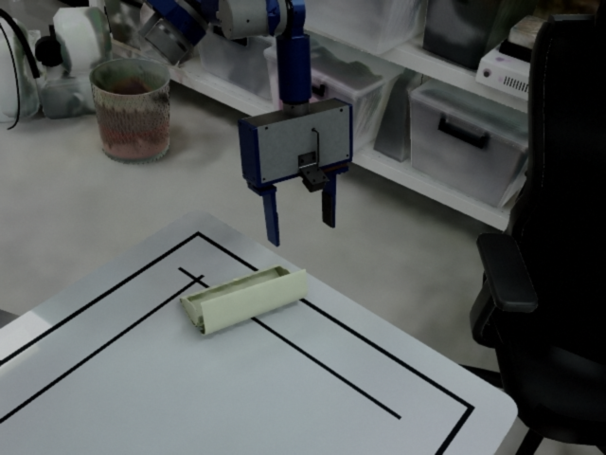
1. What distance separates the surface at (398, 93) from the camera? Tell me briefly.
About 222 centimetres.
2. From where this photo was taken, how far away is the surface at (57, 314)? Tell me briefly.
Looks like 95 centimetres.
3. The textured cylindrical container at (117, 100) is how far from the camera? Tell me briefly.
The textured cylindrical container at (117, 100) sits about 234 centimetres away.
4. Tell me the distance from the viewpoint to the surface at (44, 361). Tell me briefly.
That's 88 centimetres.
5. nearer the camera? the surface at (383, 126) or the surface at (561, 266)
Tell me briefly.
Looks like the surface at (561, 266).
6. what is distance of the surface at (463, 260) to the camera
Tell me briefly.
About 229 centimetres from the camera.
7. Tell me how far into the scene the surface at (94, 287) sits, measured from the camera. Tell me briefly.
Around 99 centimetres.
